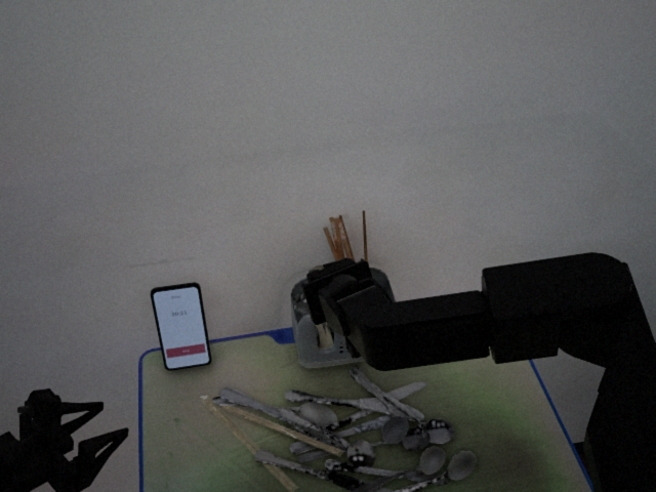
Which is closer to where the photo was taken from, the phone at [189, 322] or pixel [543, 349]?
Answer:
Pixel [543, 349]
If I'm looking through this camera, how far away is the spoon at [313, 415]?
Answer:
1.154m
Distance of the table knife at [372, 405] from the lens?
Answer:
1.171m
